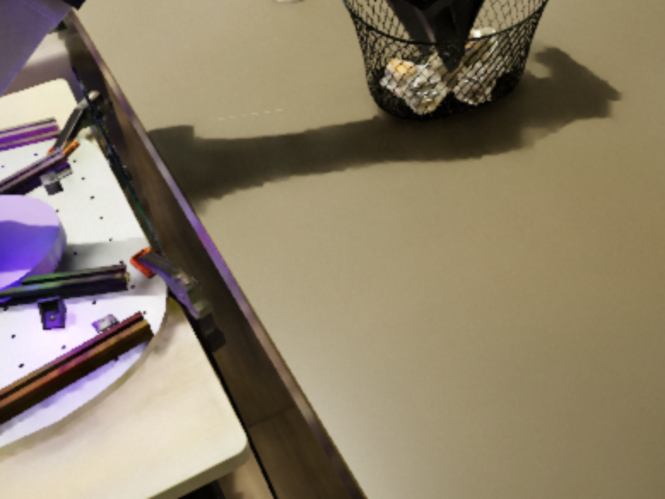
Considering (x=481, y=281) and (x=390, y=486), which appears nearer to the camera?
(x=390, y=486)

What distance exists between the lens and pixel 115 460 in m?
0.645

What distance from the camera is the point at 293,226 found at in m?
0.653

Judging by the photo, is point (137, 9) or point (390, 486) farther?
point (137, 9)

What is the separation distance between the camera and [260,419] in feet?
5.213

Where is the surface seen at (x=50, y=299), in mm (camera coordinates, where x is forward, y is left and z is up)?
(741, 270, -48)

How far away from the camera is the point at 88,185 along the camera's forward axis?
889 millimetres

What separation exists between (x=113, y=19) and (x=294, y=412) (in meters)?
0.920

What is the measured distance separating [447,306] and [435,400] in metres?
0.084

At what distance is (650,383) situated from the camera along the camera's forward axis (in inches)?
20.17

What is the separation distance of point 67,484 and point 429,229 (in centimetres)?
36.5

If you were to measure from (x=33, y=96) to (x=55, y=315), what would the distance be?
439 mm

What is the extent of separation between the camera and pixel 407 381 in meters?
0.532

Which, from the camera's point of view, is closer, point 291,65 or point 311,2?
point 291,65

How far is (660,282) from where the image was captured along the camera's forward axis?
57.2cm

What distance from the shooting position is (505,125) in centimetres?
72.3

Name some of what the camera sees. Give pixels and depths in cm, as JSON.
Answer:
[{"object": "black wire basket", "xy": [388, 108], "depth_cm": 75.2}]

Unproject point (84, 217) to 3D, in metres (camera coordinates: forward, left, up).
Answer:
(0.849, 0.273, 0.035)
